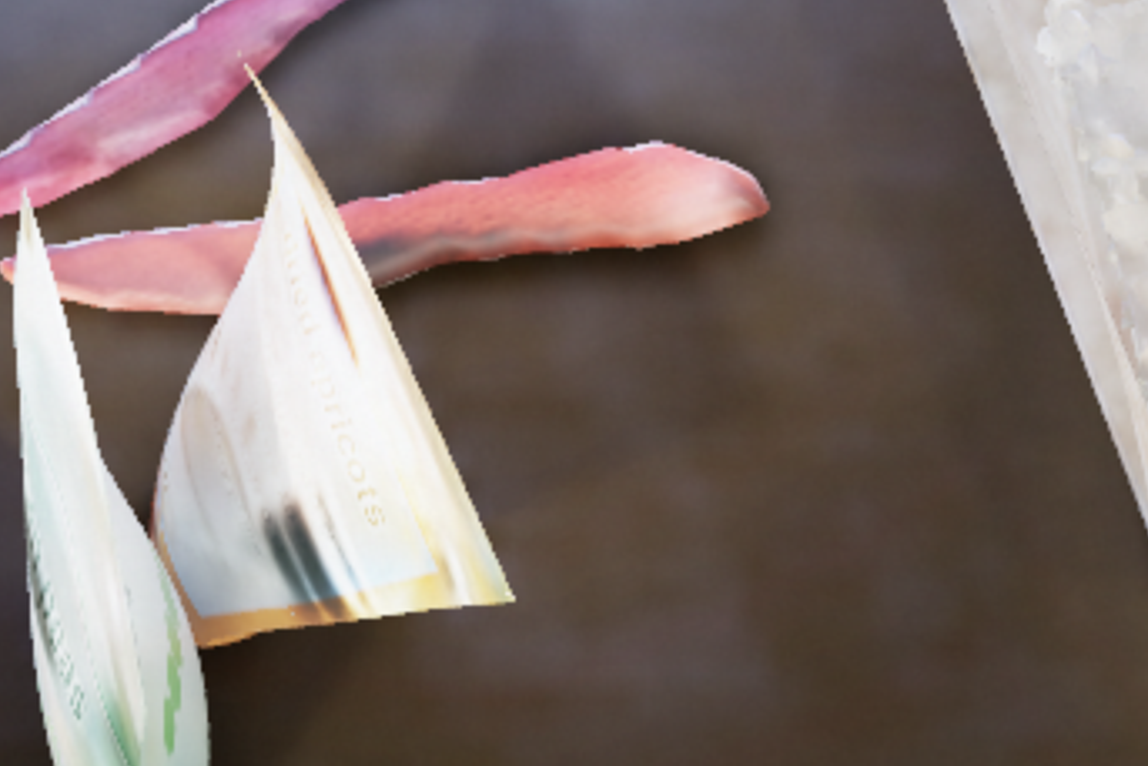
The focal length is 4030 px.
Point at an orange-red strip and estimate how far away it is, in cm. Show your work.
Position in the image: (627, 209)
Edges: (545, 164), (559, 254)
Size in pixels = sqrt((559 - 545)^2 + (254 - 164)^2) = 91 px
Real size ≈ 2.1 cm
Depth = focal length * real size / size in pixels = 4030 * 2.1 / 91 = 93.0 cm
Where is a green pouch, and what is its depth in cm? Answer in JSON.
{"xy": [105, 670], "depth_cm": 70.4}
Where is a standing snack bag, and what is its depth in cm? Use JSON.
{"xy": [296, 496], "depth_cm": 76.8}
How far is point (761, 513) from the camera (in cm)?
88.3
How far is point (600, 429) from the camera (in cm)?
89.1
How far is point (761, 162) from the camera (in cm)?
91.3
